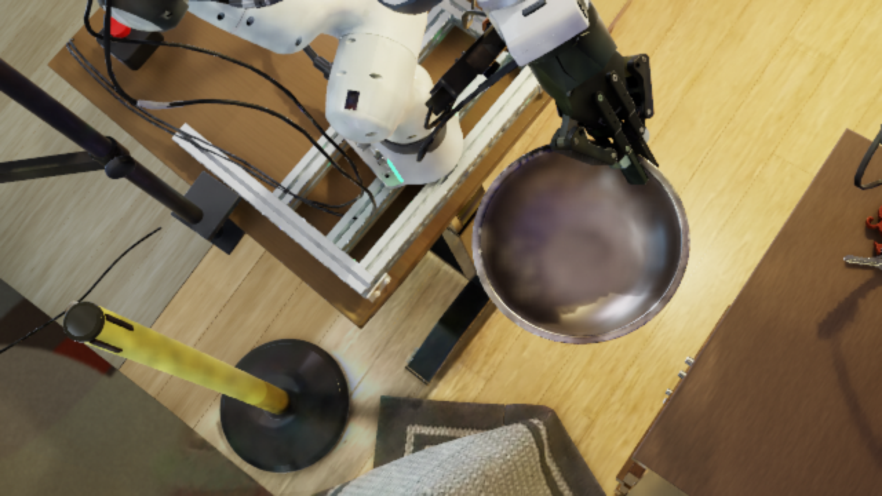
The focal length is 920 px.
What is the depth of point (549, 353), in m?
2.34
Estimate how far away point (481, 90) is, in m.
0.81
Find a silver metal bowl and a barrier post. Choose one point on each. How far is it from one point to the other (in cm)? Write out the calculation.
Silver metal bowl: pixel (582, 256), depth ≈ 91.3 cm
Barrier post: pixel (262, 418), depth ≈ 234.9 cm
Gap across the image ≈ 73.2 cm
Depth gap = 234.9 − 91.3 = 143.6 cm
Straight-line distance = √(gap across the image² + depth gap²) = √(73.2² + 143.6²) = 161.2 cm
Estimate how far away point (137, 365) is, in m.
2.51
